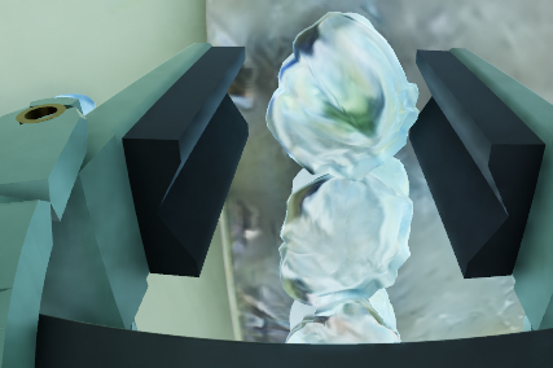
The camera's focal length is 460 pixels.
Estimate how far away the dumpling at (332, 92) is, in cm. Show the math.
Physical size: about 3.4 cm
Edge pixels: (292, 43), (388, 160)
Size in the image = sqrt((388 - 292)^2 + (160 - 43)^2) = 151 px
Depth = focal length * physical size / size in the image = 460 * 3.4 / 151 = 10.4 cm
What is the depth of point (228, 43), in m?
0.11
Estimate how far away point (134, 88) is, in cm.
6.6
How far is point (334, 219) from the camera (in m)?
0.11
